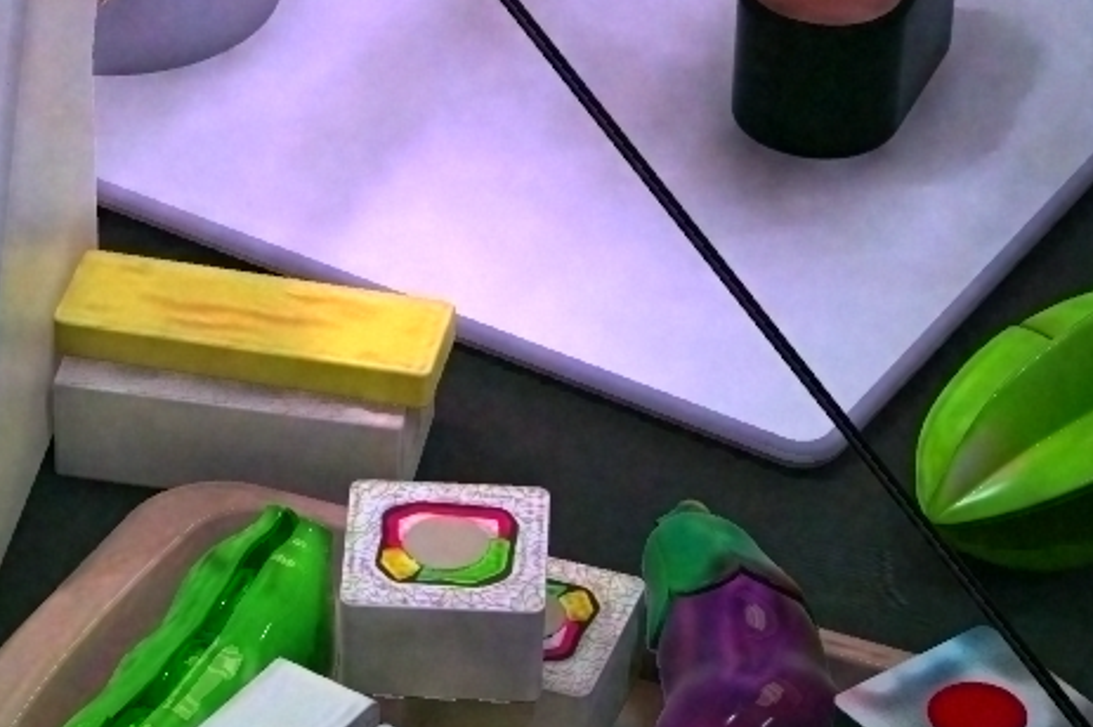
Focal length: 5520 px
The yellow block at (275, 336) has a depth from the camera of 107.0 centimetres.
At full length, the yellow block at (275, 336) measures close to 7.7 centimetres.
